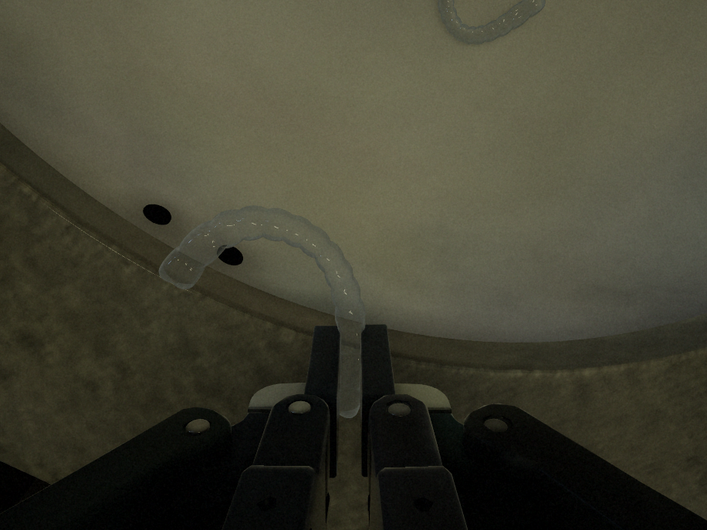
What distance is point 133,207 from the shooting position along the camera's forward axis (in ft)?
0.70

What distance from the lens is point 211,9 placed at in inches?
10.51

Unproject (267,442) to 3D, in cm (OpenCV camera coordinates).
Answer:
(-1.5, 3.2, 10.4)

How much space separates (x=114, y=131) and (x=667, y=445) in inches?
9.56

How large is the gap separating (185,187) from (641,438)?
7.87 inches

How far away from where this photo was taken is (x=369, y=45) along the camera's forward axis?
0.28 m

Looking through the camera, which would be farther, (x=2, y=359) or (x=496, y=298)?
(x=496, y=298)

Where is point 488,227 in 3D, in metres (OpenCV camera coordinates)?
(0.063, -0.017, 0.268)

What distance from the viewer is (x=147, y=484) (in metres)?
0.10

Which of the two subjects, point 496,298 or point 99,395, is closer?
point 99,395

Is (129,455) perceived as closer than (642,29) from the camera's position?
Yes

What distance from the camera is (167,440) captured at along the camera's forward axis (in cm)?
10.4

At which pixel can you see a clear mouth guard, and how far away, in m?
(303, 232), 0.140 m

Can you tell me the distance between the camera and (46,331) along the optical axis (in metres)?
0.19

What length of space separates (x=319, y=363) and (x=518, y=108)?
0.665 feet

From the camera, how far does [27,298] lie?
0.622 feet

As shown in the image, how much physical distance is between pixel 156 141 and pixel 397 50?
4.96 inches

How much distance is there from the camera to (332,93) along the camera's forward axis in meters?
0.28
